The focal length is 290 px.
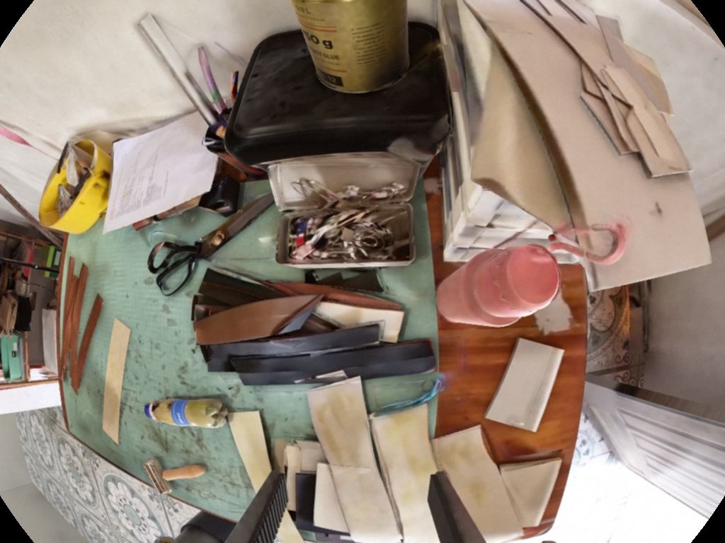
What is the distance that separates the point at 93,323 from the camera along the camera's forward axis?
0.465 metres

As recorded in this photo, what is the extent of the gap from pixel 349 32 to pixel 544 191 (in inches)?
7.95

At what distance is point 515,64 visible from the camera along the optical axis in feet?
0.555

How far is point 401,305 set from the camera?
0.397 meters

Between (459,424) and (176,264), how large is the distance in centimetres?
51.5

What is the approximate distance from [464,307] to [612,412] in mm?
1252

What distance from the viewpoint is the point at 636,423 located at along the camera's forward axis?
2.121 ft

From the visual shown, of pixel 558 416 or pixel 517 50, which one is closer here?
pixel 517 50

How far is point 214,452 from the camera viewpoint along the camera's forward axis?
396 mm

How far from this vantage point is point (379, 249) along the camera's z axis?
1.133 feet

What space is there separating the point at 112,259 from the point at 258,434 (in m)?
0.490

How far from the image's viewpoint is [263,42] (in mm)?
311

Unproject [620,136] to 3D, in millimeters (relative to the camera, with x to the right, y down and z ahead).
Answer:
(192, -101, 141)

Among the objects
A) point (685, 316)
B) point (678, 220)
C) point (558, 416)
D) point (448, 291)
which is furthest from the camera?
point (685, 316)

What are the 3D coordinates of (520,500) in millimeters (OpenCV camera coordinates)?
(244, 355, 311)

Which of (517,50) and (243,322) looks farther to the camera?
(243,322)

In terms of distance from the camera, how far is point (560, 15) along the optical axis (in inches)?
6.94
